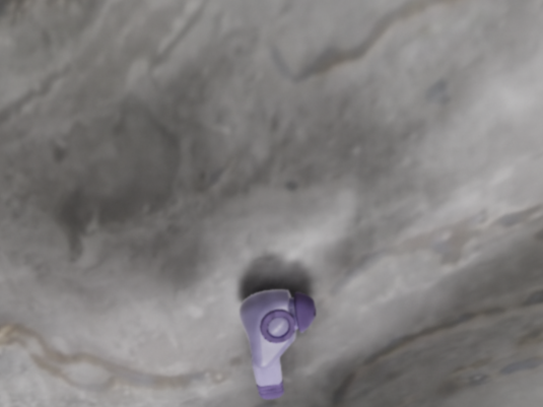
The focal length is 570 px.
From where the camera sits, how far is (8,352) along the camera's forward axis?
0.13 m

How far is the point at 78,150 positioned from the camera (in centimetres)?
11.4

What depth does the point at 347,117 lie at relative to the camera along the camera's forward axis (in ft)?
0.36

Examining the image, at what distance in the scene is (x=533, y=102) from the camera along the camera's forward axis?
0.361 ft

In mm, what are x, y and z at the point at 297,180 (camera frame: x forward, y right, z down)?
(116, 6, -4)

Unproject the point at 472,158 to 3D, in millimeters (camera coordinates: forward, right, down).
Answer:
(115, 40, -8)

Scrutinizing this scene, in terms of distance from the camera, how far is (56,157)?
4.49 inches

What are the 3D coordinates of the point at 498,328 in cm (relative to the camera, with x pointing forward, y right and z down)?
(13.1, 5.4, 3.0)

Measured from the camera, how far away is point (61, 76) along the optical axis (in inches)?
4.25

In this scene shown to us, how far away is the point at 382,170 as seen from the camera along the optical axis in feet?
0.38

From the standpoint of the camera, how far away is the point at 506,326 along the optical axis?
5.17 inches

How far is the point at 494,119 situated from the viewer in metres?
0.11
